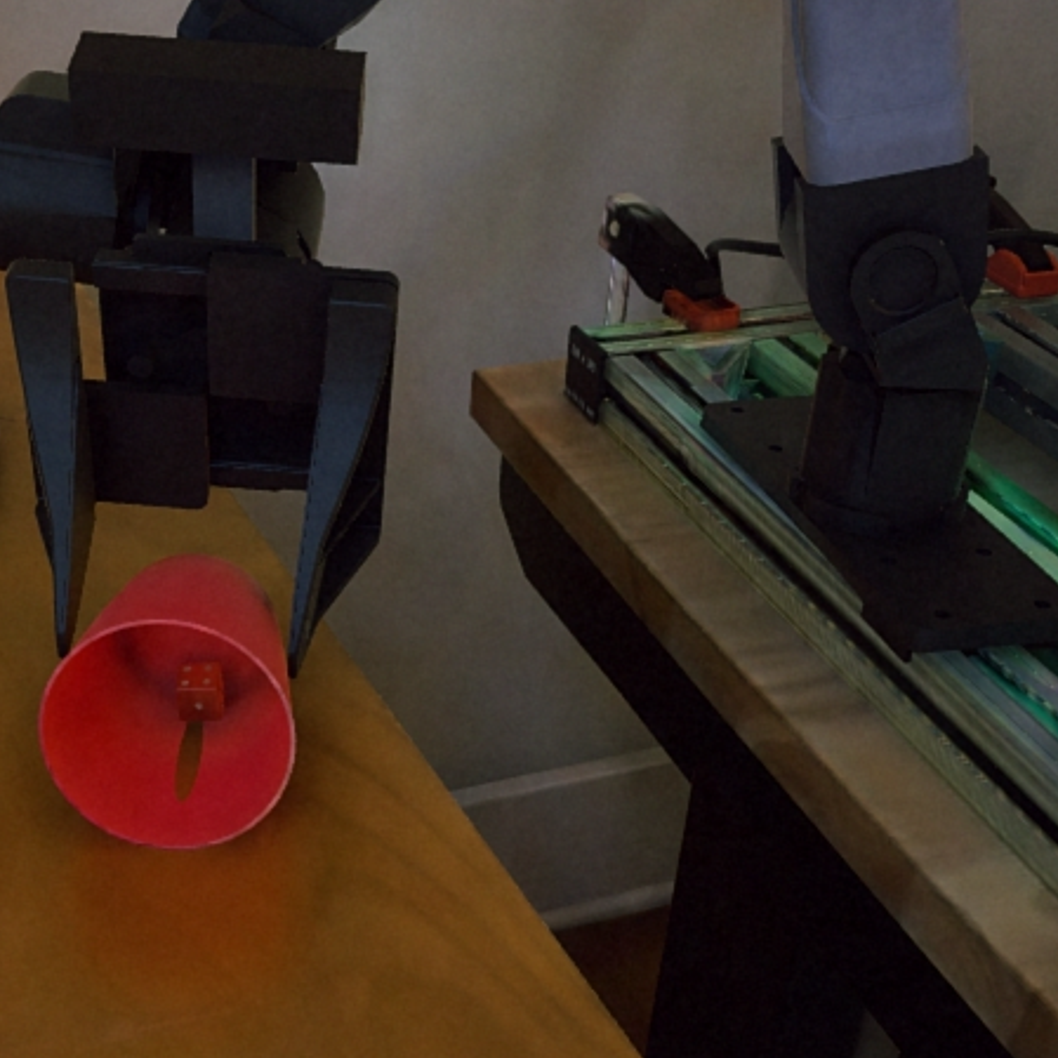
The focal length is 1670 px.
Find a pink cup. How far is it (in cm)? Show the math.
Position in the image: (83, 734)
Endpoints: (94, 824), (273, 603)
Span in pixels = sqrt((273 - 94)^2 + (824 - 603)^2) = 284 px
Real span: about 9.2 cm
Distance = focal length * real span / span in pixels = 1670 * 9.2 / 284 = 54.1 cm
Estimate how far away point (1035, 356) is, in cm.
81.8
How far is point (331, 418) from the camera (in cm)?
53.3
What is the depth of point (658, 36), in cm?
118.8
